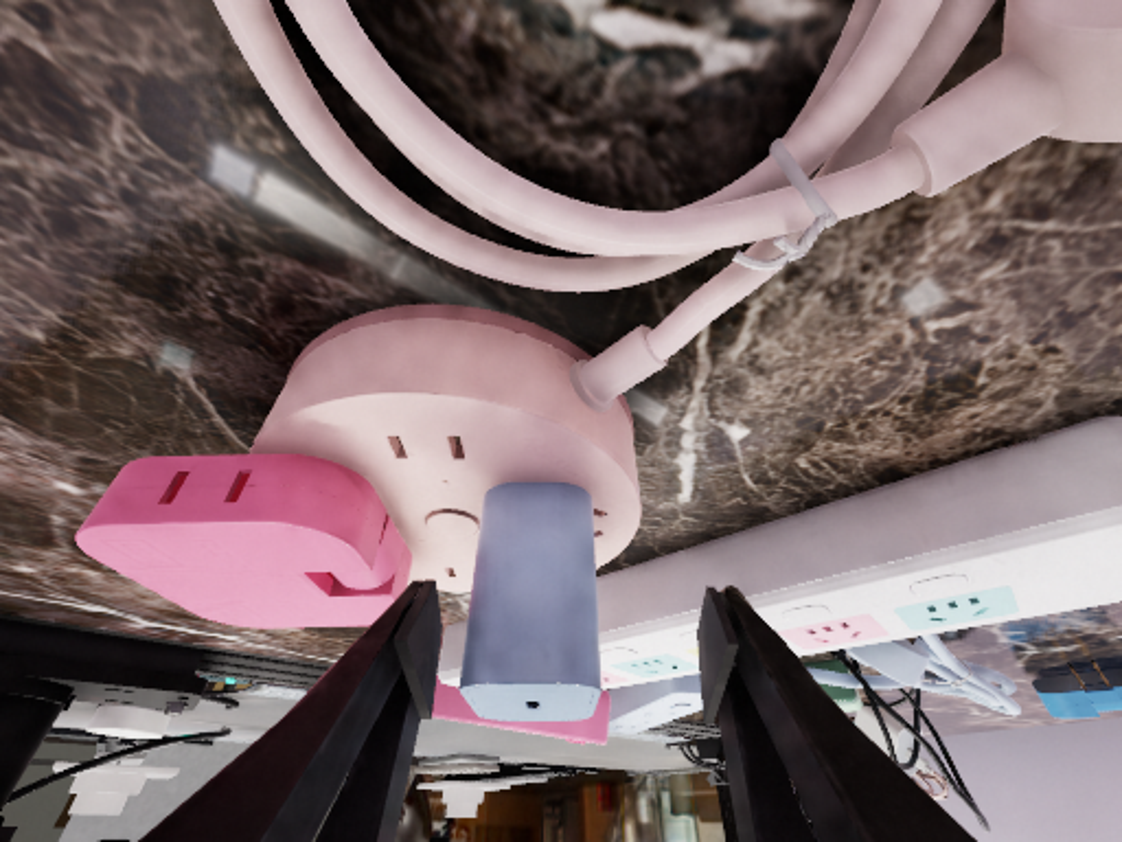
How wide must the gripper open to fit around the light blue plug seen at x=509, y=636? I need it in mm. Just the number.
26
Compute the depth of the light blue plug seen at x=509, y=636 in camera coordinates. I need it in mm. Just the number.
87
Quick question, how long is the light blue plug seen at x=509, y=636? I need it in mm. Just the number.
54
